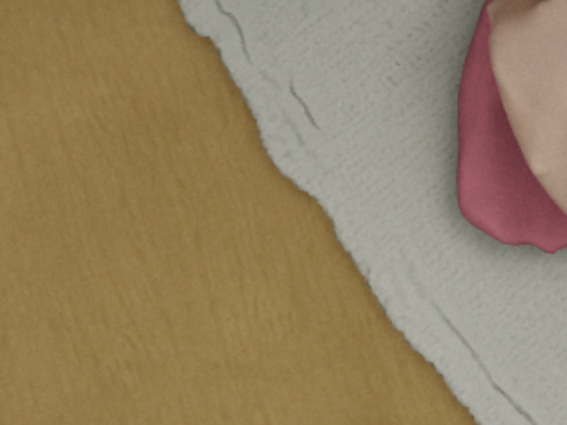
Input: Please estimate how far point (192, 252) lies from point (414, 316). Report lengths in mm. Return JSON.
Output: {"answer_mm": 116}
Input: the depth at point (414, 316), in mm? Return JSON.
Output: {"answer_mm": 1035}
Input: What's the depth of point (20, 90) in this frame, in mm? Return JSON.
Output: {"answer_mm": 1077}
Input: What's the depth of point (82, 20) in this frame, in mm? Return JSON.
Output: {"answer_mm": 1079}
